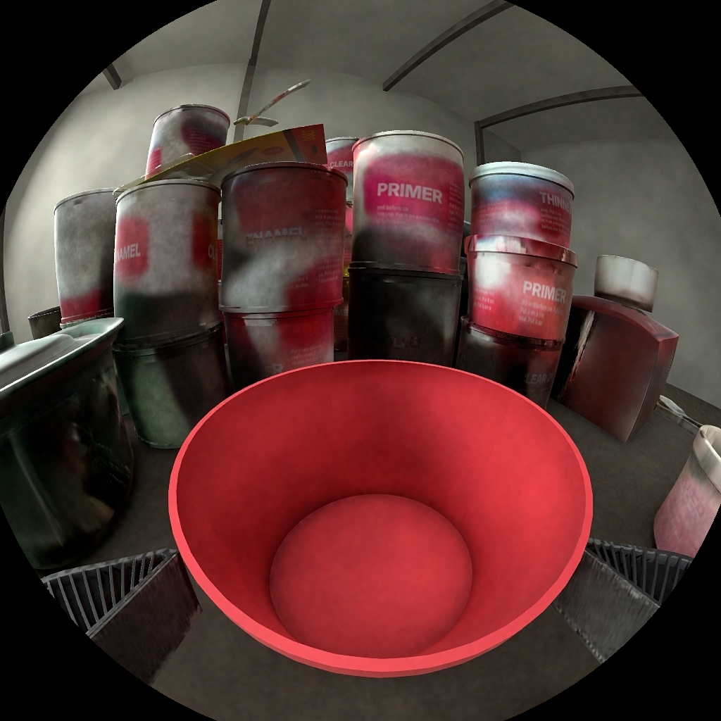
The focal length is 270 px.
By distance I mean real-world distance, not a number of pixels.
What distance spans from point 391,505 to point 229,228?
21.7 centimetres

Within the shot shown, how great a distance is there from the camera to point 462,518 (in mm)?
110

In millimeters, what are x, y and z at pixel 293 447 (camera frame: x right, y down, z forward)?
(-30, 39, 112)

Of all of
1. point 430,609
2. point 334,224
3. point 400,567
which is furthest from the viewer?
point 334,224

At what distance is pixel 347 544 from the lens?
0.355 ft

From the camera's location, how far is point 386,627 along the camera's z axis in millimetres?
67

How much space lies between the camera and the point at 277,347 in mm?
187

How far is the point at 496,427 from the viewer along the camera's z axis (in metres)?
0.095

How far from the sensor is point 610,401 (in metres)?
0.173

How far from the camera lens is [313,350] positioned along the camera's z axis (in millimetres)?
203

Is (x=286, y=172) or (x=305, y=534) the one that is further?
(x=286, y=172)

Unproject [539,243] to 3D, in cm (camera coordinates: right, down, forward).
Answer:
(13.1, -8.6, 15.2)

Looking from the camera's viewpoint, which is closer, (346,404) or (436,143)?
(346,404)

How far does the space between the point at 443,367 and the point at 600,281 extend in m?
0.248

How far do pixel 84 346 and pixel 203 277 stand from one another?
0.117 meters

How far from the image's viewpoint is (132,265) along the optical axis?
0.454 ft

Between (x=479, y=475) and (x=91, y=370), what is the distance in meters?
0.205
